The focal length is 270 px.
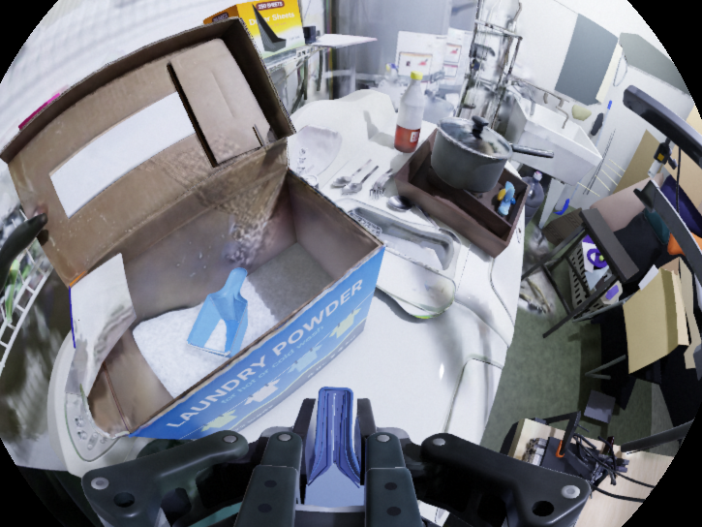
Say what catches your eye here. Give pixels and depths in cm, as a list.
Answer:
- cardboard box (137, 324): 26.2 cm
- light blue scoop (224, 304): 32.2 cm
- clear elongated container (416, 281): 47.7 cm
- washing machine (479, 394): 41.3 cm
- black furniture (605, 241): 95.4 cm

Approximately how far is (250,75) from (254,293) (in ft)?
0.928

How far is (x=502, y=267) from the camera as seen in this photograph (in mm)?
544

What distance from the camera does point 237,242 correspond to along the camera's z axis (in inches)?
12.45

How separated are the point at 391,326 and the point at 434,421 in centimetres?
17.8

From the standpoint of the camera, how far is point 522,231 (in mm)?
682

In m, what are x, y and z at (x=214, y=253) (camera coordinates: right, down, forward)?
(-0.168, -0.012, 0.298)

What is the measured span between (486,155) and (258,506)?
0.609m

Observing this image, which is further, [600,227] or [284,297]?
[600,227]

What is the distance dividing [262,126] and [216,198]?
0.090m

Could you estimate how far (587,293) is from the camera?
1275 mm

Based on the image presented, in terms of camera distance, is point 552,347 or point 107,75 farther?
point 552,347

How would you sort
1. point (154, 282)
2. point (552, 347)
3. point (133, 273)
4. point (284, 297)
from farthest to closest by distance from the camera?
point (552, 347)
point (284, 297)
point (154, 282)
point (133, 273)

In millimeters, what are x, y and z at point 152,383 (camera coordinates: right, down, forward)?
(-222, 136, 219)

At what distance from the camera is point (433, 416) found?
35.9 cm

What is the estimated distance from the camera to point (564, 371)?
1228 mm

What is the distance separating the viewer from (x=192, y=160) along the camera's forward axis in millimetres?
211

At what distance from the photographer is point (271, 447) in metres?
0.069
